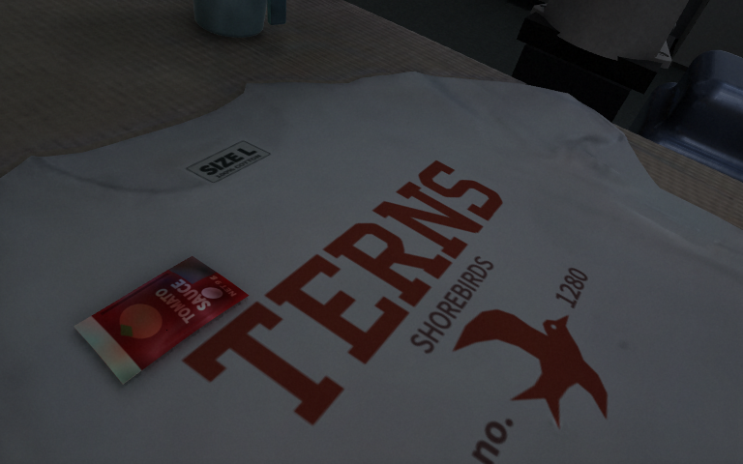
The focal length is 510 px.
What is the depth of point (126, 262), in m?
0.25
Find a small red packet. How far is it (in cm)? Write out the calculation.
Pixel: (170, 298)
Edges: (98, 355), (216, 271)
Size in the image = √((216 − 98)² + (355 − 271)²) = 145 px
True size ≈ 6.5 cm
Distance = focal length × true size / size in the image = 510 × 6.5 / 145 = 22.9 cm
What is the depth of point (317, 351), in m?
0.24
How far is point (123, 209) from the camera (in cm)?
28.0
